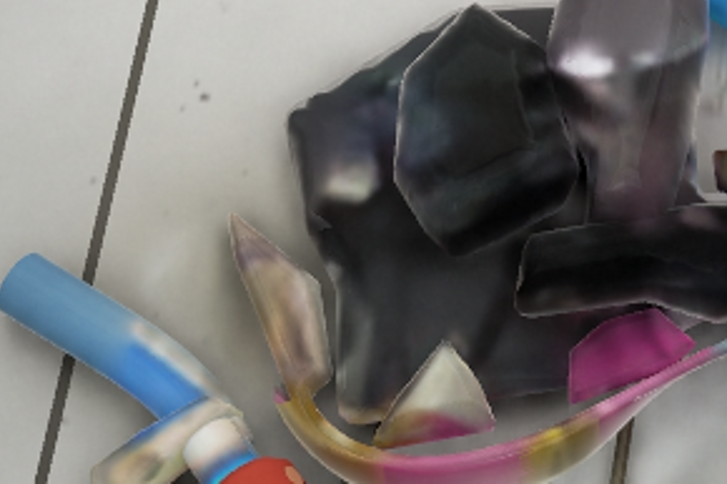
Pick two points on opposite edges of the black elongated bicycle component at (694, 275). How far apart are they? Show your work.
Physical size ≈ 3.8 cm
Opposite edges: (694, 206), (694, 315)
Size in the image = 315 − 206 = 109 px
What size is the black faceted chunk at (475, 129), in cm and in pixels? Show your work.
Physical size ≈ 7.4 cm
Opposite edges: (433, 43), (525, 228)
Size in the image = √((525 − 433)² + (228 − 43)²) = 207 px
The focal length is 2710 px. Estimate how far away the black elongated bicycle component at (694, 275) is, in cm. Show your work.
Depth = focal length × physical size ÷ size in the image = 2710 × 3.8 ÷ 109 = 94.5 cm
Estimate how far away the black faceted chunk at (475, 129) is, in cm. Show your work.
Depth = focal length × physical size ÷ size in the image = 2710 × 7.4 ÷ 207 = 96.9 cm
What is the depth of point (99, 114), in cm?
102.4
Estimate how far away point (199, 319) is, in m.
0.984
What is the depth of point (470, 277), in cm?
95.9
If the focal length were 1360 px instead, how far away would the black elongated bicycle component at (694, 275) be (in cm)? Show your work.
Depth = focal length × physical size ÷ size in the image = 1360 × 3.8 ÷ 109 = 47.4 cm
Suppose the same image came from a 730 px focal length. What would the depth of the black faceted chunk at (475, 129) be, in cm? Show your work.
Depth = focal length × physical size ÷ size in the image = 730 × 7.4 ÷ 207 = 26.1 cm
